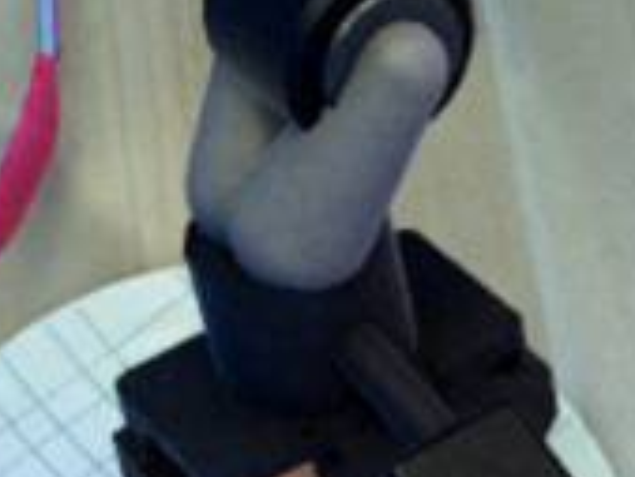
From where the picture was taken, pixel <223, 396> is about 0.840 meters away.
The camera is separated from pixel <103, 13> by 1.119 meters.
Comparing pixel <336, 358> and pixel <137, 215>, the smaller distance from the camera belongs to pixel <336, 358>.
Between pixel <625, 185> and pixel <216, 174>, the greater distance from the camera belongs to pixel <625, 185>.
The estimated depth of pixel <373, 332> from the camera is 0.811 meters.
The segment joining pixel <216, 174> and pixel <336, 358> has a length of 0.059 meters.
